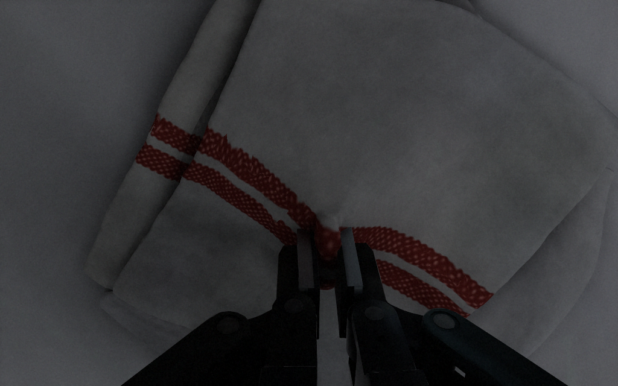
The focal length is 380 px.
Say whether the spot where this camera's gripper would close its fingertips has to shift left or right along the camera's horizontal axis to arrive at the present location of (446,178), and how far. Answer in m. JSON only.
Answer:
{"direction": "right", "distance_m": 0.048}

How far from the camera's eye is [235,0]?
13.0 centimetres

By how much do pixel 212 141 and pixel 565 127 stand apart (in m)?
0.128

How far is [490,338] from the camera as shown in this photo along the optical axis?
95mm

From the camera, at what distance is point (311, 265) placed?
0.399 ft

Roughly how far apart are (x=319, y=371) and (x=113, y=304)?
101 mm

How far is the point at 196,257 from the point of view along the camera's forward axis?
0.555 ft

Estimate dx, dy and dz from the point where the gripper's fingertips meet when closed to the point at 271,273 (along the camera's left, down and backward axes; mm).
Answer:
(22, 14, -16)

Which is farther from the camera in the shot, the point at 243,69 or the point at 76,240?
the point at 76,240

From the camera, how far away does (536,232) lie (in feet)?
0.499

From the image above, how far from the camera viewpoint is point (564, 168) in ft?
0.464

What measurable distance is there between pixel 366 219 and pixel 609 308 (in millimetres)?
172

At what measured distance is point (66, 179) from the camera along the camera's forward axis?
0.615ft

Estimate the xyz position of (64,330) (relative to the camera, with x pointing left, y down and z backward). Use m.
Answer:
(0.141, 0.080, -0.222)

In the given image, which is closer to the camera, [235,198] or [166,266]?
[235,198]

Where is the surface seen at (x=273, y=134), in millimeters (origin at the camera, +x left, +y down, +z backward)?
(12, -20, -132)

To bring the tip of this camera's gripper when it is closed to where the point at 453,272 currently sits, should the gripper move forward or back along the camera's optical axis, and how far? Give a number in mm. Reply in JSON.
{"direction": "forward", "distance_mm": 19}

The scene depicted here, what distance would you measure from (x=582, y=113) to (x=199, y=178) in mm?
143

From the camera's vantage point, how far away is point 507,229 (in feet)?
0.507

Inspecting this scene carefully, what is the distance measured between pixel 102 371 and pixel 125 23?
0.200m

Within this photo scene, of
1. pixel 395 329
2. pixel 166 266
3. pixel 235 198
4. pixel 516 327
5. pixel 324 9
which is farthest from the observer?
pixel 516 327

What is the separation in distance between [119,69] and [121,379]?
0.605 feet

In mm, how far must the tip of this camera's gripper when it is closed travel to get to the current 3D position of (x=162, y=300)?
77

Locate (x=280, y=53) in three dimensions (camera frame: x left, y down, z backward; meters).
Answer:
(0.009, -0.045, -0.124)

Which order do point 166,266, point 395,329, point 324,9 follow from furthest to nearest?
point 166,266
point 324,9
point 395,329

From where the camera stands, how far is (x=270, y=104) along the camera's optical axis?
12.9 cm

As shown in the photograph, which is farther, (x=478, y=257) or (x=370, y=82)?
(x=478, y=257)
